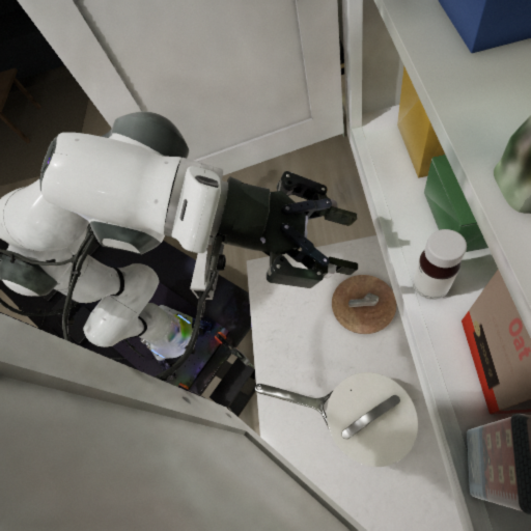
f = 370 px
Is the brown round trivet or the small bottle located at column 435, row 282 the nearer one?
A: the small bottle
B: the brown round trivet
A
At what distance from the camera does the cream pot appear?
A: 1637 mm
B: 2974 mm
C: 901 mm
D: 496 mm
C
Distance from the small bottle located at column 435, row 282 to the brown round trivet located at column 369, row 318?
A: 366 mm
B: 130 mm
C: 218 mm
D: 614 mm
D
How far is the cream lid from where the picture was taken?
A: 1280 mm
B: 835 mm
B
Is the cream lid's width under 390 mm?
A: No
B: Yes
B
